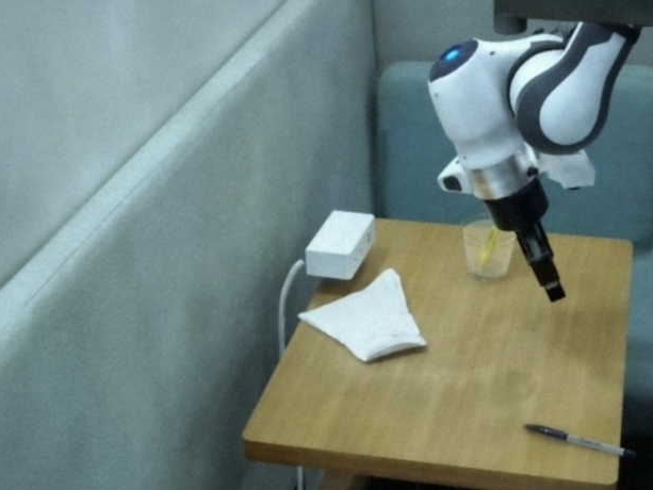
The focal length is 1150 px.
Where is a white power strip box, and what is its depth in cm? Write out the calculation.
Location: (332, 246)
Endpoints: (318, 280), (360, 213)
Size in pixels = sqrt((360 - 318)**2 + (280 - 213)**2) = 79 px
Real size ~ 12.8 cm
Distance = focal length * real size / size in pixels = 1150 * 12.8 / 79 = 186.3 cm
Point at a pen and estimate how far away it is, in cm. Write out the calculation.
Location: (585, 441)
Endpoints: (525, 425), (634, 456)
Size in pixels = sqrt((634 - 525)**2 + (456 - 425)**2) = 113 px
Real size ~ 14.4 cm
Distance = focal length * real size / size in pixels = 1150 * 14.4 / 113 = 146.5 cm
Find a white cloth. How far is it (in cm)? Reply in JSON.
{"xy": [371, 309], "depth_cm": 172.6}
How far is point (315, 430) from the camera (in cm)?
148.5
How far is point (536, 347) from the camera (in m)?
1.646
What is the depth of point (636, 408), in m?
2.097
